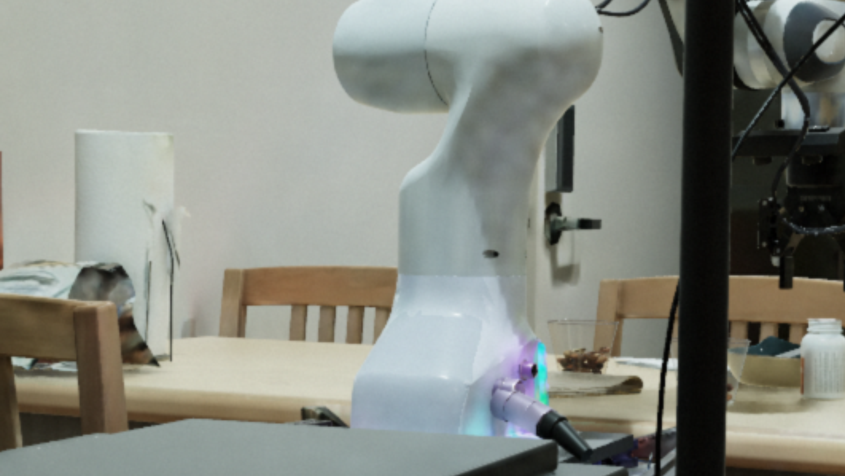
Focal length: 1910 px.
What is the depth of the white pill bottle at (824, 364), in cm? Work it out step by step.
Real size ≈ 8.9 cm
Edge pixels: (824, 318), (824, 400)
Size in pixels = 400 − 318 = 82 px
Depth = focal length × real size / size in pixels = 1910 × 8.9 / 82 = 207.3 cm
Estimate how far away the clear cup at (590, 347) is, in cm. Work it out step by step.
Real size ≈ 7.2 cm
Edge pixels: (552, 347), (612, 347)
Size in pixels = 612 − 552 = 60 px
Depth = focal length × real size / size in pixels = 1910 × 7.2 / 60 = 229.2 cm
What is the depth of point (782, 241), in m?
2.158
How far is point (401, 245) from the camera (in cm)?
160.8
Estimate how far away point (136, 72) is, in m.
2.933
